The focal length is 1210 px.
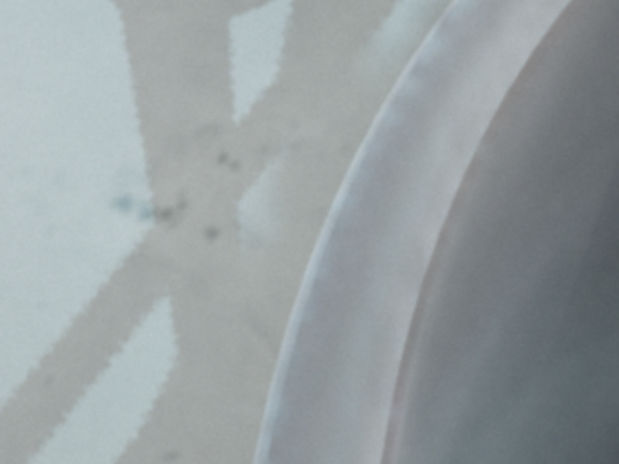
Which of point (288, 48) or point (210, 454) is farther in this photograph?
point (288, 48)

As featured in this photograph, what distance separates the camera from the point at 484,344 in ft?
0.547

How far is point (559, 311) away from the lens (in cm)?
19.9

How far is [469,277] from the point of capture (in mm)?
129

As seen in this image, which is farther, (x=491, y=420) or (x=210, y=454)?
(x=210, y=454)

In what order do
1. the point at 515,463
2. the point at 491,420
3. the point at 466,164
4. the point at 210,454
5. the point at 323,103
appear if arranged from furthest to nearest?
the point at 323,103 > the point at 210,454 > the point at 515,463 > the point at 491,420 > the point at 466,164

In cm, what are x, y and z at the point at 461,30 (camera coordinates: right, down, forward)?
(1.4, -1.8, 10.9)

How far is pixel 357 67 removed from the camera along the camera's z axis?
1.323 feet

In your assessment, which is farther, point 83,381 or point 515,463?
point 83,381

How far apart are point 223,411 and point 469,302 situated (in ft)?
0.706

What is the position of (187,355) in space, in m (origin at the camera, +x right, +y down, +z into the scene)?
(-0.035, 0.036, 0.352)

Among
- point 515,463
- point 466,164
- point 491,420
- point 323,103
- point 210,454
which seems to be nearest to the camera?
point 466,164

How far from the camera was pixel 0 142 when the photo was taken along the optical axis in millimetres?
385

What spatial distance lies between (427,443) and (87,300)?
0.720ft

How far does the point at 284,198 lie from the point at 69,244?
0.068 metres

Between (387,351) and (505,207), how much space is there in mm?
40

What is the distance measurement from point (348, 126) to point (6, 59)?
0.385 feet

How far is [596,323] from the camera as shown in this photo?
0.727ft

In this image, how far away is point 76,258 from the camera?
14.40 inches

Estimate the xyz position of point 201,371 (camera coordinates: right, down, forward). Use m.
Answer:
(-0.031, 0.040, 0.350)

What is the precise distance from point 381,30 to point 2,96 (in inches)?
5.07

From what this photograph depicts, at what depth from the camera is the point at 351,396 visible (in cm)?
9.2

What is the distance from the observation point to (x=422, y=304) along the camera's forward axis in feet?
0.321
